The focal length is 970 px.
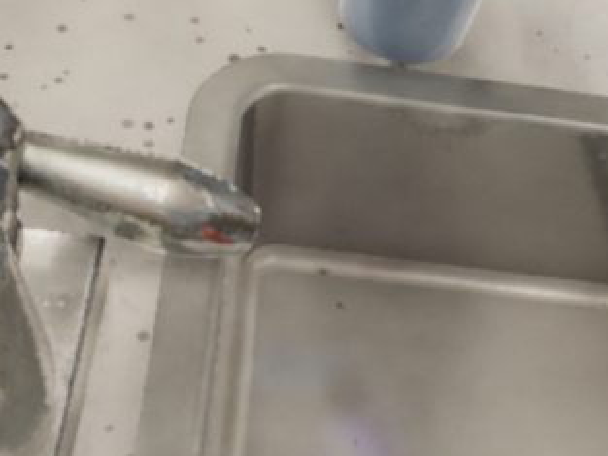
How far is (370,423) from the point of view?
0.289 metres

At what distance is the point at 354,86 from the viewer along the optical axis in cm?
27.3

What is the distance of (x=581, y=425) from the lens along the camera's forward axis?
0.299 m

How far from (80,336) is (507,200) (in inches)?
5.94

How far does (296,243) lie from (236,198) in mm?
109

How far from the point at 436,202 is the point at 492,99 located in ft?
0.127

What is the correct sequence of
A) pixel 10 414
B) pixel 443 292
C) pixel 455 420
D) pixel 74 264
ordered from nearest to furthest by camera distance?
pixel 10 414, pixel 74 264, pixel 455 420, pixel 443 292

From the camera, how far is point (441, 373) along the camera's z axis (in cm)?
30.3

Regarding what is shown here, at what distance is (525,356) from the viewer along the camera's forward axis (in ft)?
1.020

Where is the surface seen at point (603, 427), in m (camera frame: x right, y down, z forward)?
(0.093, 0.062, 0.299)

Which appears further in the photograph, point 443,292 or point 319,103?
point 443,292

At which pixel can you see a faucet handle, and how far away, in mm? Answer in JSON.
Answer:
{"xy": [208, 224], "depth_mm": 204}

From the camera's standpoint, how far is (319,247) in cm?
31.7

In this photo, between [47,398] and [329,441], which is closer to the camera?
[47,398]

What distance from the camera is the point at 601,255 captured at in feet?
1.033

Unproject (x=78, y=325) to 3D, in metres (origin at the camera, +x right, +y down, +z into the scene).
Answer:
(-0.047, 0.020, 0.200)

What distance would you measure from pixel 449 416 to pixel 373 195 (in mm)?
72

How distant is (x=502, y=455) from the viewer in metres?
0.289
